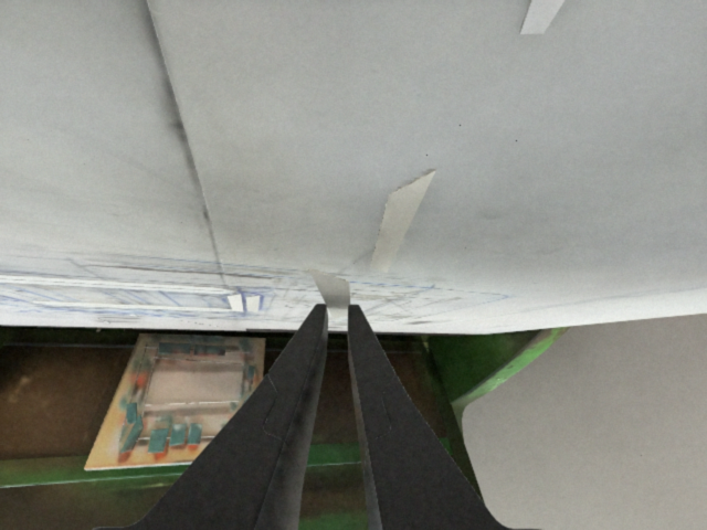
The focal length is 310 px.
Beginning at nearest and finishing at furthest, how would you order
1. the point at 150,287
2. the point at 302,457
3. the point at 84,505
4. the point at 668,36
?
the point at 668,36
the point at 302,457
the point at 150,287
the point at 84,505

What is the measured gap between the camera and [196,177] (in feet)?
0.25

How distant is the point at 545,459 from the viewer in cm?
117.3

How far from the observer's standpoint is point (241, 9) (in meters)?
0.04

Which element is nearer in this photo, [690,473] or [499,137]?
[499,137]

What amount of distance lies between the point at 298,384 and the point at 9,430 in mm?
697

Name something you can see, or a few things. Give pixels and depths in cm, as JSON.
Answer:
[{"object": "white strip", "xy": [534, 21], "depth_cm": 3.9}, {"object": "off-white strip", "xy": [335, 289], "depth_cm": 9.2}]

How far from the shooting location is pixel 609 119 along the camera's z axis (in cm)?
5.7

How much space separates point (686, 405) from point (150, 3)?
4.090 feet

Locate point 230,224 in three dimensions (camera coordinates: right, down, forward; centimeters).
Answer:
(-4.0, -1.3, 10.1)

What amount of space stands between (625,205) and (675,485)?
1.21m

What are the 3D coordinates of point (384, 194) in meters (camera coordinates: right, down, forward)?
(0.008, -0.019, 0.083)

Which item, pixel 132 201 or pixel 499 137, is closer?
pixel 499 137

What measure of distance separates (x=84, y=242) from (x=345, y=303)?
0.10 meters

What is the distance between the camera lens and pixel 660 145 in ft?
0.21

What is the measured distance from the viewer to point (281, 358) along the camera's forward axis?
0.285ft

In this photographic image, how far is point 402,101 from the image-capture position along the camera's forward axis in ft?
0.17

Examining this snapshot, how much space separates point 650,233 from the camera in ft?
0.36
